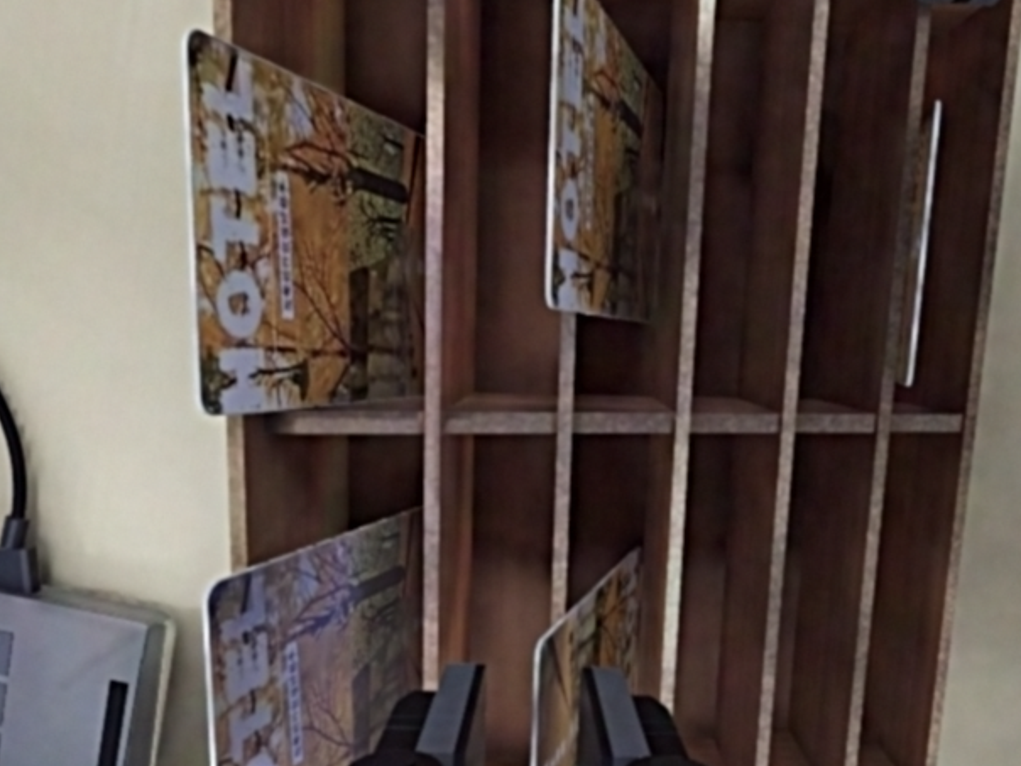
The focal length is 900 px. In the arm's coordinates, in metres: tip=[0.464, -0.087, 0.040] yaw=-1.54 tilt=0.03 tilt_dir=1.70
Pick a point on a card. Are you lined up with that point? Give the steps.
Card: pixel (308, 303)
Spot straight below the gripper: (533, 710)
Offset right in the picture ≈ -0.041 m
Offset up in the picture ≈ 0.069 m
Picture right, in the arm's axes = (cos(yaw), sin(yaw)) = (cos(-1.54), sin(-1.54)) = (0.031, -1.000)
Picture up, in the arm's axes = (-sin(yaw), cos(yaw)) = (1.000, 0.031)
Move = offset right * picture right + offset up * picture up = -0.041 * (0.031, -1.000) + 0.069 * (1.000, 0.031) = (0.068, 0.043) m
Goal = tip + move = (0.464, -0.087) + (0.068, 0.043) = (0.532, -0.044) m
Distance to move = sqrt(0.068^2 + 0.043^2) = 0.080 m
Lined up (within 0.02 m)? 0.080 >= 0.02, so no
